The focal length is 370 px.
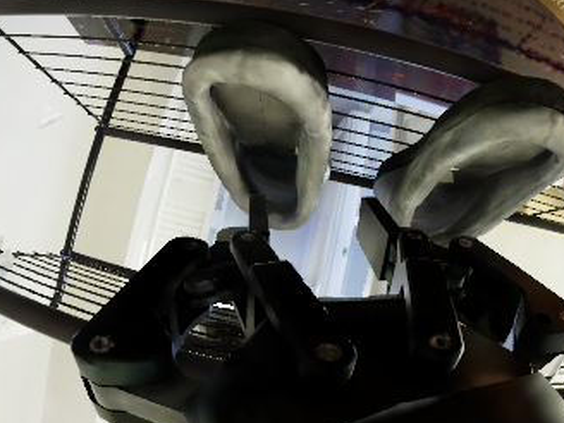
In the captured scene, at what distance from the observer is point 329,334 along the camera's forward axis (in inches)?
3.00

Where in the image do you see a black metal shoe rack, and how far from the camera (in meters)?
(49, 324), 0.146 meters

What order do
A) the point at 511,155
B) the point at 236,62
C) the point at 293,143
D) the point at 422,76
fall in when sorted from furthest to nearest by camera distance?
1. the point at 422,76
2. the point at 293,143
3. the point at 511,155
4. the point at 236,62

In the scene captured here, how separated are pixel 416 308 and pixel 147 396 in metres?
0.065

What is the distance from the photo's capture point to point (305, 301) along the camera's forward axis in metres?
0.086

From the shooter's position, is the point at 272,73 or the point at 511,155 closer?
the point at 272,73

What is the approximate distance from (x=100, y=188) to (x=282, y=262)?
4.001ft

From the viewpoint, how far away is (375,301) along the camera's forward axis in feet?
0.314

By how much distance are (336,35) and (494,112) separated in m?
0.087

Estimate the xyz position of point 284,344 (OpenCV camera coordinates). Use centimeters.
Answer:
(0.1, 3.0, 8.0)

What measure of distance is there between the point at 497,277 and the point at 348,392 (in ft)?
0.225

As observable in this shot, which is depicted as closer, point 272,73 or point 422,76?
point 272,73

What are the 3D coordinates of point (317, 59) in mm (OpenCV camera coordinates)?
(19, -77, 178)

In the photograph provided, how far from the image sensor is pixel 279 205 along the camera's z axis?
1.024 ft

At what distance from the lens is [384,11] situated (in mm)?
326

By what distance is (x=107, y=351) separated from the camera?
71mm

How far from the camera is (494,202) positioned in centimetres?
24.0

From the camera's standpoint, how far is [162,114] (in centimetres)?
120.4
